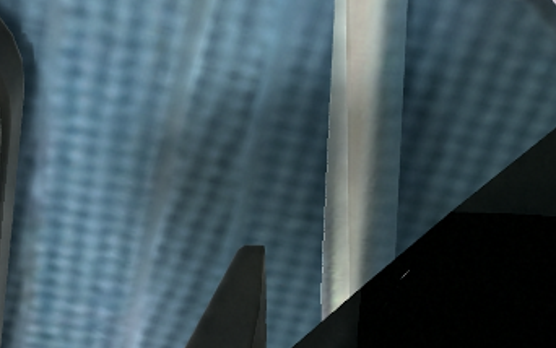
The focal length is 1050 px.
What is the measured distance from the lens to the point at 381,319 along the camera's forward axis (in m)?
0.023

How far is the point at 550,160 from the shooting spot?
0.062ft

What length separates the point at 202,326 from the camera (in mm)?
114

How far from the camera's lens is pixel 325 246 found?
0.165m

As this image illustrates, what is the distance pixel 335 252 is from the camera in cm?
16.6

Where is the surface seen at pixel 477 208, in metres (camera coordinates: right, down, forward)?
(0.003, 0.001, 0.018)

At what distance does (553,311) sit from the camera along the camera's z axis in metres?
0.024

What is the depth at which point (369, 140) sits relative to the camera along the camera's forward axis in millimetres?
147

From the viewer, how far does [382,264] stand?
0.532 ft

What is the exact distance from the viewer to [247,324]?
114 mm
